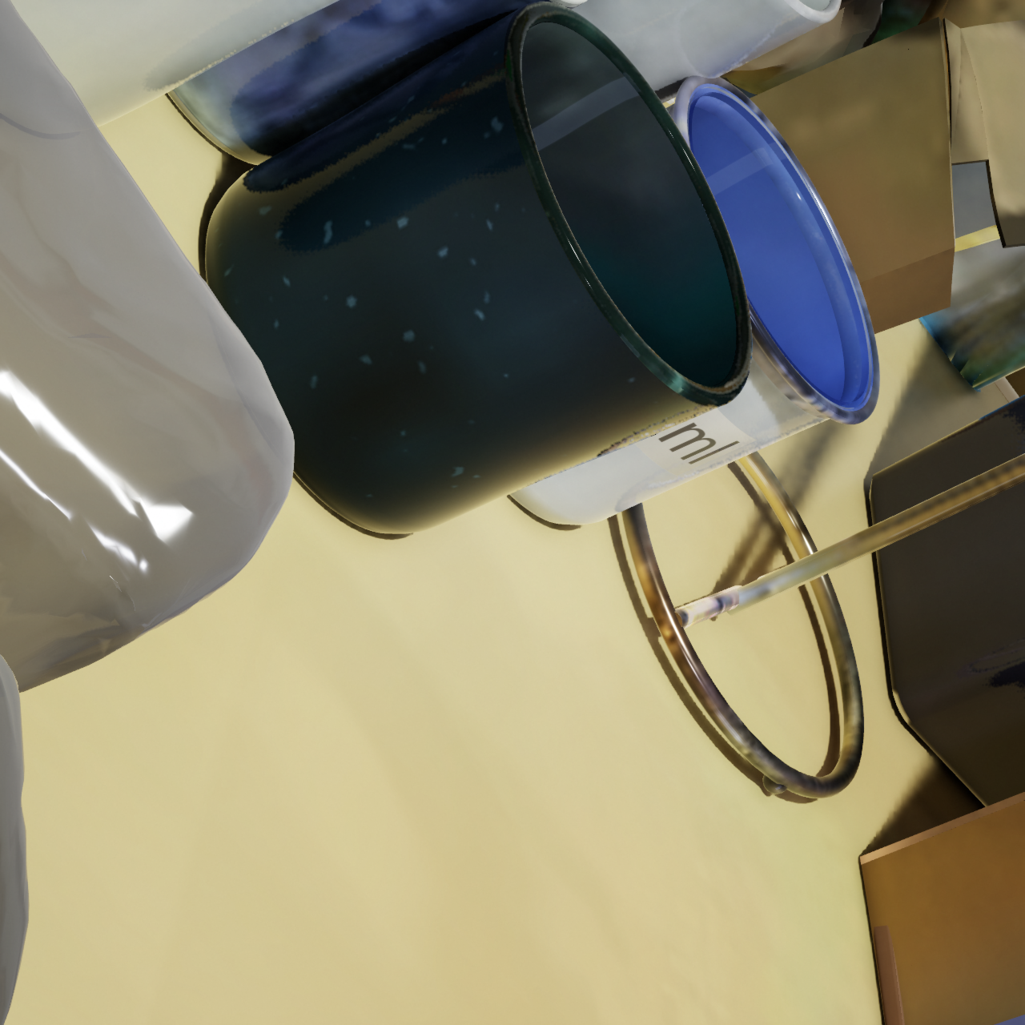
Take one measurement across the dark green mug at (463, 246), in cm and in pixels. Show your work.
Actual size ≈ 9.7 cm
Endpoints: (390, 87), (566, 470)
Apparent size = √((566 − 390)² + (470 − 87)²) = 422 px
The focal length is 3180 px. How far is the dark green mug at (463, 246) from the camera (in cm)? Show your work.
Depth = focal length × actual size / apparent size = 3180 × 9.7 / 422 = 73.1 cm
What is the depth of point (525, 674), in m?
0.81
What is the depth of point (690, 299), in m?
0.78
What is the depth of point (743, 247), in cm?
88.3
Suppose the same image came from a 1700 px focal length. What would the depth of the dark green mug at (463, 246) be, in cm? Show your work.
Depth = focal length × actual size / apparent size = 1700 × 9.7 / 422 = 39.1 cm
